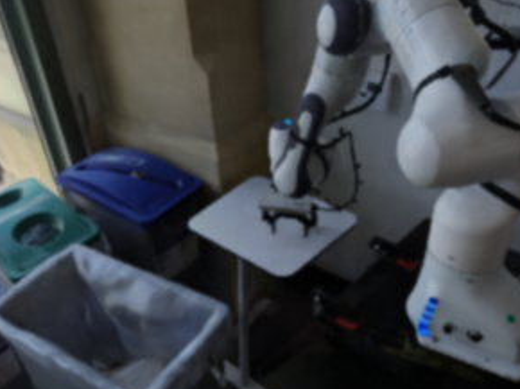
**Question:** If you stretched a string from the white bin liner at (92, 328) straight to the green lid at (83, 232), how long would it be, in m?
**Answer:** About 0.33 meters.

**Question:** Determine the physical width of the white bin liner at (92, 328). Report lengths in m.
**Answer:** About 0.29 meters.

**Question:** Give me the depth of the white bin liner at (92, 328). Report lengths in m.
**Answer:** About 1.27 meters.

